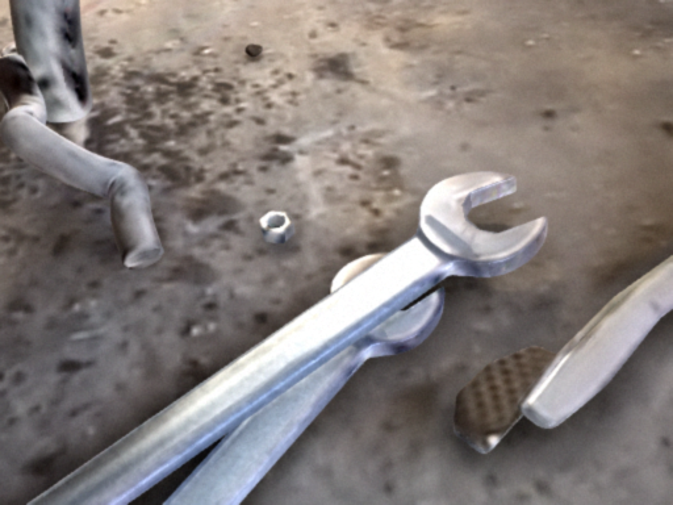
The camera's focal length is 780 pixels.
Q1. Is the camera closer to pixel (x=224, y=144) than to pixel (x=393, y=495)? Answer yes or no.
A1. no

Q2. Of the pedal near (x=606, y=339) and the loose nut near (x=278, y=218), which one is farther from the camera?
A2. the loose nut

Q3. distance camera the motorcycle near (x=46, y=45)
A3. roughly 277 mm

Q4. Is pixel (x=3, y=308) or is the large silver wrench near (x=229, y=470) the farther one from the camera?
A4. pixel (x=3, y=308)

